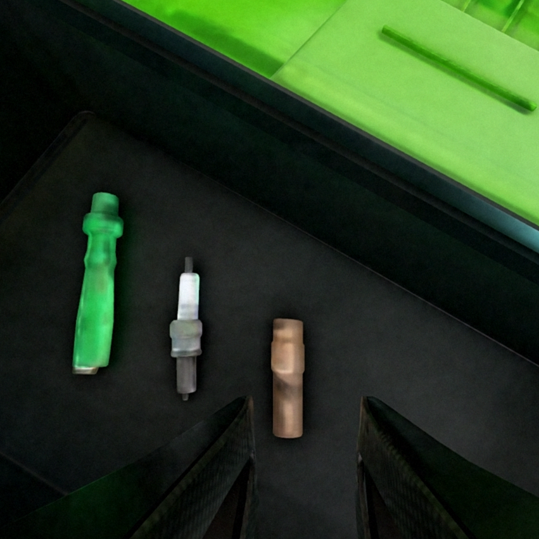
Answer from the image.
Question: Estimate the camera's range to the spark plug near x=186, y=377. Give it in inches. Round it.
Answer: Roughly 7 in.

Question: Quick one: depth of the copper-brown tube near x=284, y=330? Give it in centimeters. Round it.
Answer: Approximately 16 cm.

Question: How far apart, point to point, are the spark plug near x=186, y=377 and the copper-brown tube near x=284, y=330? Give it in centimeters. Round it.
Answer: About 5 cm apart.

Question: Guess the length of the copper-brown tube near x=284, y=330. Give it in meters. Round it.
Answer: It's 0.05 m long.

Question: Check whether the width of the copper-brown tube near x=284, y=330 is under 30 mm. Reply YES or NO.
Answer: YES.

